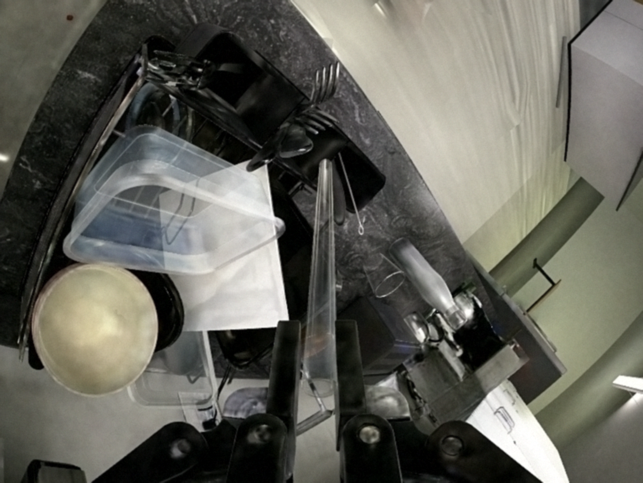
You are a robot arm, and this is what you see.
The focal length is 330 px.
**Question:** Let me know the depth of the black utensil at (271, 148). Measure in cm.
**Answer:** 20.1

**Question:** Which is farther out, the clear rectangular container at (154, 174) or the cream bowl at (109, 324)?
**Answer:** cream bowl

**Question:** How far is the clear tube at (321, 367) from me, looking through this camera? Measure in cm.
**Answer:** 8.4

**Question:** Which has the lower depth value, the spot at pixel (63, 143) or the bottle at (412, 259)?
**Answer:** spot at pixel (63, 143)

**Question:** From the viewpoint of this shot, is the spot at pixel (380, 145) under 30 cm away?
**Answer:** no

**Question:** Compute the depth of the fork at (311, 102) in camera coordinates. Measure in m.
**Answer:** 0.228

